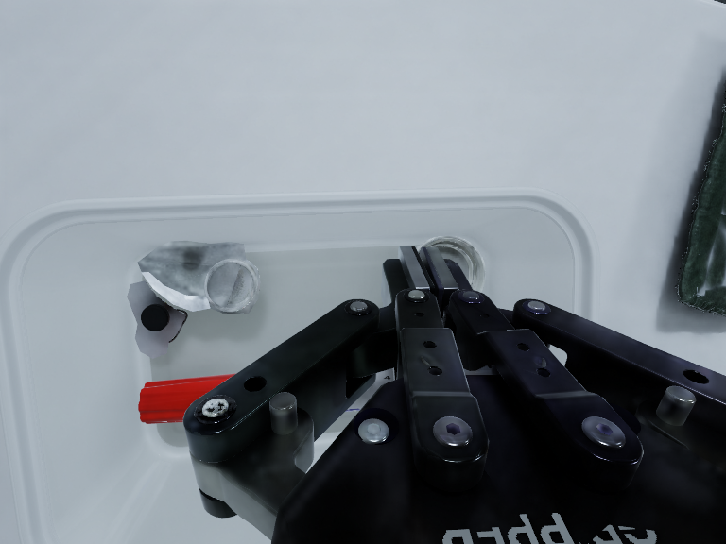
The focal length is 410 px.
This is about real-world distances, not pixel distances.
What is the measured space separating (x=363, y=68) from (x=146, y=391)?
14.8 cm

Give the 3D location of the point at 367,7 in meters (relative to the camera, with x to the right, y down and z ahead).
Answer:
(0.002, -0.103, 0.161)

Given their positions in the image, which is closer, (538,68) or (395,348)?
(395,348)

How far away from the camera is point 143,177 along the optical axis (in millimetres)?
157

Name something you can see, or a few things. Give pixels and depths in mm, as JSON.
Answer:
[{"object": "grey packaging scrap", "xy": [173, 263], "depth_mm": 149}, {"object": "black disc", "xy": [153, 317], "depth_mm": 151}]

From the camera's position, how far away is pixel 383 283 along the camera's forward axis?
0.152 metres

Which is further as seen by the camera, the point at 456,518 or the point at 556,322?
the point at 556,322

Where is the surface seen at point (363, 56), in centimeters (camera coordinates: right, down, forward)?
(0.0, -8.5, 16.3)

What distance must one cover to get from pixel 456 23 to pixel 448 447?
16.4 centimetres

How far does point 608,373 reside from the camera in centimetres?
10.2

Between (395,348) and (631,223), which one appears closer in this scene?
(395,348)

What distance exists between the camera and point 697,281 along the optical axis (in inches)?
6.92

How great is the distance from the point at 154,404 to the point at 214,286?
0.155ft

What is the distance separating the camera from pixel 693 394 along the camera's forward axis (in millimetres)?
89

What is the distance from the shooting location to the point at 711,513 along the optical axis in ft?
0.216

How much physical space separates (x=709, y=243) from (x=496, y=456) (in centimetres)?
16.6

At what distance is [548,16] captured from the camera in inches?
6.71

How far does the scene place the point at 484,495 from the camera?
67mm
